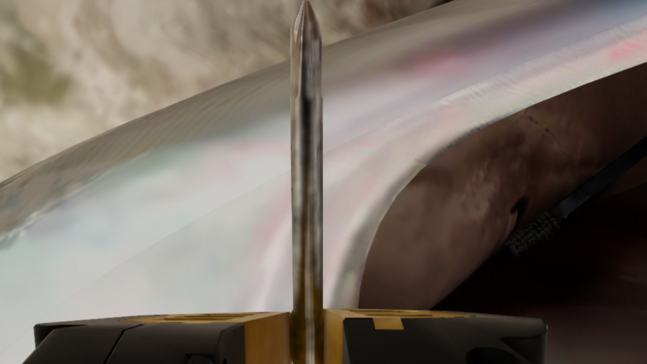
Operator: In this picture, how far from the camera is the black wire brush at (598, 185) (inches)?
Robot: 16.6 inches
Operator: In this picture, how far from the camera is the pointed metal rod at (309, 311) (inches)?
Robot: 4.8 inches
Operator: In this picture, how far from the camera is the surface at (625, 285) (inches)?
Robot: 14.6 inches
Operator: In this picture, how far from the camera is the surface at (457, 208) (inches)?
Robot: 14.2 inches
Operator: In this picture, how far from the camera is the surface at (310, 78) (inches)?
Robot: 4.3 inches
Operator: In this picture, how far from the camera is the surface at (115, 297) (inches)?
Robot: 6.9 inches
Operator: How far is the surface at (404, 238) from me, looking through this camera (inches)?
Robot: 13.2 inches
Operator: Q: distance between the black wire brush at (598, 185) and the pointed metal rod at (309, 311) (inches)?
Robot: 14.5 inches
